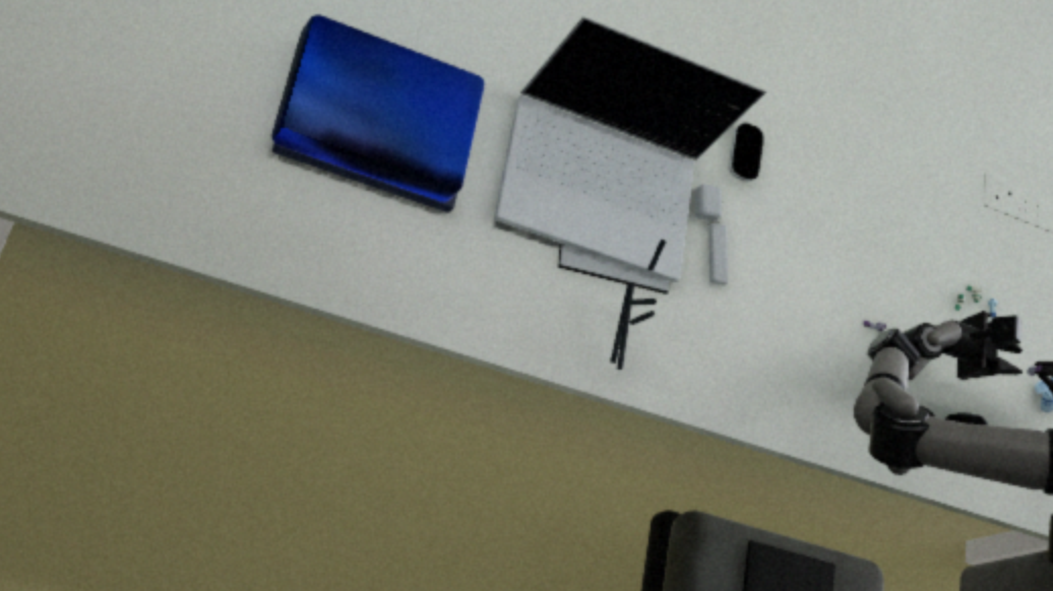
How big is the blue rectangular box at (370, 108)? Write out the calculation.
Physical size ≈ 27.6 cm
Opposite edges: (287, 80), (471, 144)
Apparent size = √((471 - 287)² + (144 - 80)²) = 195 px
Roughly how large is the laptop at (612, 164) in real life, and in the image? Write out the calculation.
Physical size ≈ 33.0 cm
Opposite edges: (578, 249), (660, 48)
Apparent size = √((660 - 578)² + (249 - 48)²) = 217 px
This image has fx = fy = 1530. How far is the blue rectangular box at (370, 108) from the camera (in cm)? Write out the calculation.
Distance from the camera = focal length × physical size / apparent size = 1530 × 27.6 / 195 = 216.6 cm
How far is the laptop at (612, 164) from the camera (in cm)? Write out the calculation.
Distance from the camera = focal length × physical size / apparent size = 1530 × 33.0 / 217 = 232.7 cm
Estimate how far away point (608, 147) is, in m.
2.416
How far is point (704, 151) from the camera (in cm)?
246.6
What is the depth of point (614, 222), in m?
2.370
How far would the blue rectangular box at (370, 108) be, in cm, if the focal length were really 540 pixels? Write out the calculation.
Distance from the camera = focal length × physical size / apparent size = 540 × 27.6 / 195 = 76.4 cm
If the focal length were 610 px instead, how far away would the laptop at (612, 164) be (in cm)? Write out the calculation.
Distance from the camera = focal length × physical size / apparent size = 610 × 33.0 / 217 = 92.8 cm
